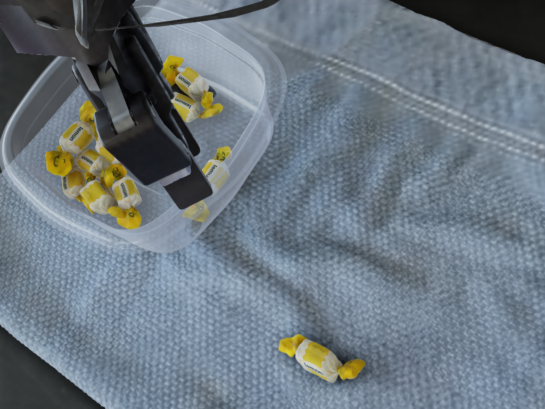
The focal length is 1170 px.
the yellow white sweet at x=95, y=190 observed depth = 0.78 m
distance camera to the spot at pixel x=167, y=156 = 0.57 m
sensor-to-spot at pixel x=216, y=269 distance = 0.74 m
the yellow white sweet at x=95, y=190 ↔ the spot at pixel x=3, y=408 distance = 0.15 m
spatial distance the spot at pixel x=216, y=269 to the spot at pixel x=167, y=156 = 0.19 m
depth reading for the spot at pixel x=502, y=379 = 0.65 m
the spot at pixel x=478, y=183 ↔ the spot at pixel x=407, y=70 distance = 0.10 m
